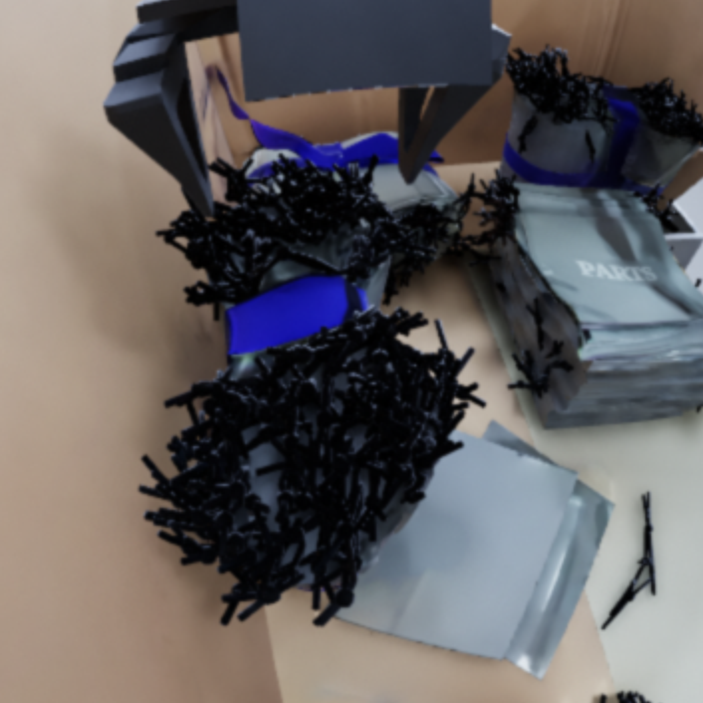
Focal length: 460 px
Determine the distance from the flat grey bag at (550, 590) to the point at (122, 96).
[A] 41.9 cm
[B] 27.7 cm
Answer: [A] 41.9 cm
please estimate depth for the point at (206, 580)
[A] 54.6 cm
[B] 26.0 cm
[C] 12.4 cm
[D] 114.5 cm
Answer: [B] 26.0 cm
quick check: the flat grey bag at (550, 590) or the point at (474, 0) closer to cam?
[A] the flat grey bag at (550, 590)
[B] the point at (474, 0)
Answer: [B] the point at (474, 0)
Depth of the point at (122, 96) from the viewer?
[A] 23.7 cm
[B] 5.8 cm
[C] 11.7 cm
Answer: [C] 11.7 cm
